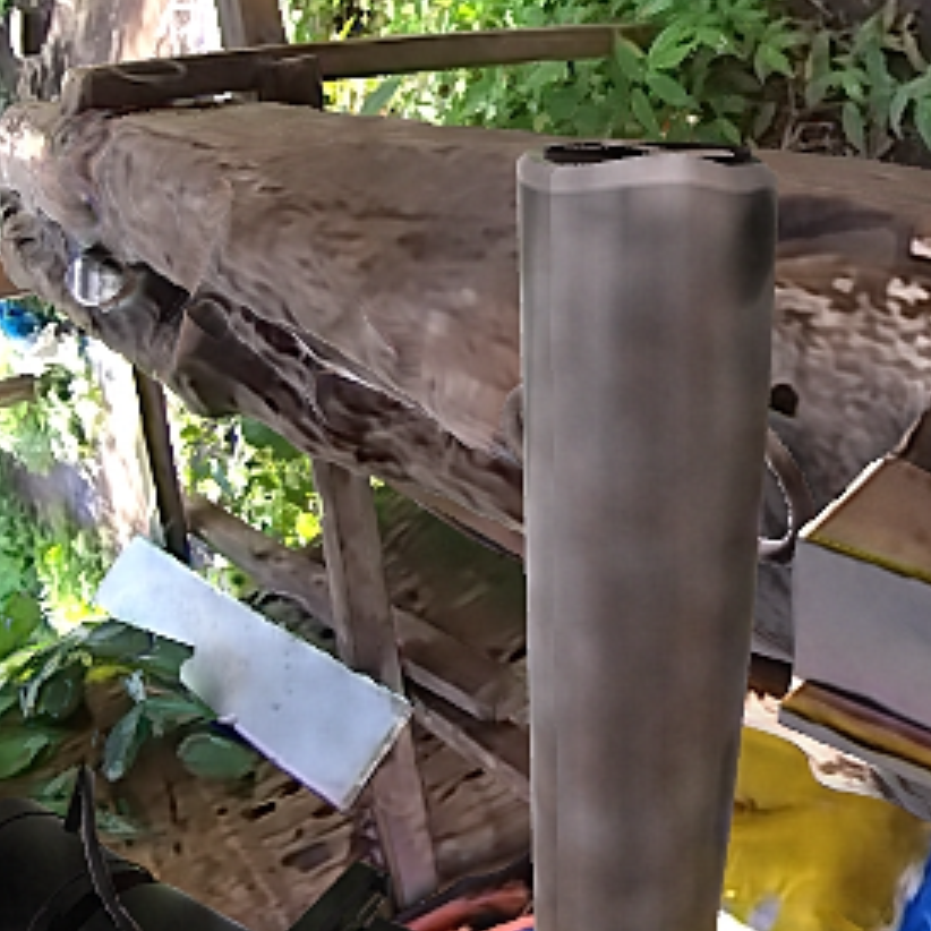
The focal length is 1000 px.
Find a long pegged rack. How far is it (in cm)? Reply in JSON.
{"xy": [919, 609], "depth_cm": 22.1}
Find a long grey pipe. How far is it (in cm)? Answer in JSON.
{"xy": [691, 256], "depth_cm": 9.2}
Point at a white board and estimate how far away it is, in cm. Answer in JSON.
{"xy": [293, 715], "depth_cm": 89.5}
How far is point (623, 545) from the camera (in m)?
0.100
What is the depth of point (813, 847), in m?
0.732
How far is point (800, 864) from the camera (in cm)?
71.0
